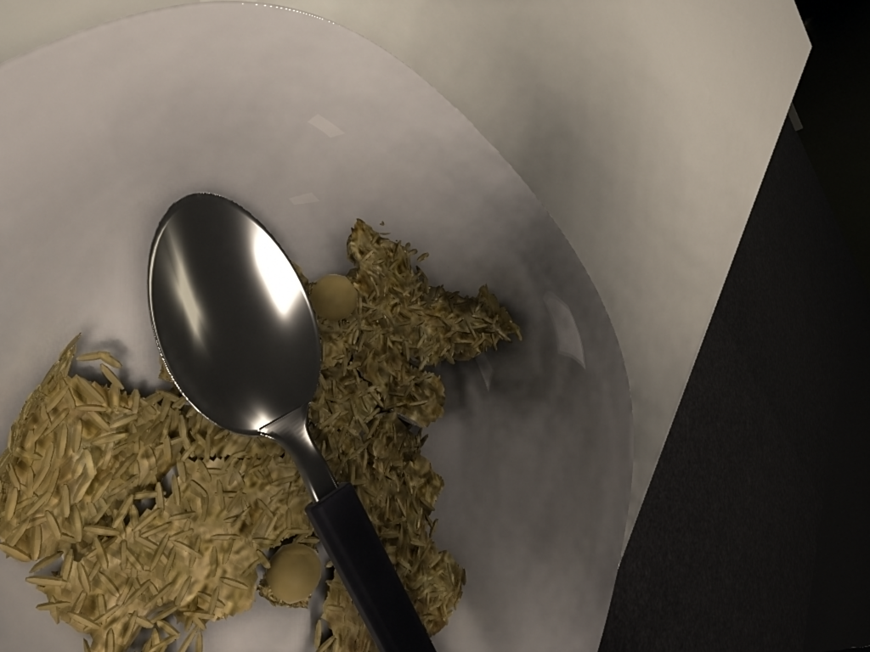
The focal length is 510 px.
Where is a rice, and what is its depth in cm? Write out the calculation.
Pixel: (368, 356)
Endpoints: (351, 341), (400, 379)
Span in the image = √((400 - 351)² + (379 - 341)²) = 62 px
True span ≈ 2.1 cm
Distance = focal length · true span / span in the image = 510 · 2.1 / 62 = 17.3 cm
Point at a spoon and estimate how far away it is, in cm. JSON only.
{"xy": [242, 311], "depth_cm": 13.3}
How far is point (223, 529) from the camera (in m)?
0.132
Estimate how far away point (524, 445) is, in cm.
19.3
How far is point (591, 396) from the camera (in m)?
0.193
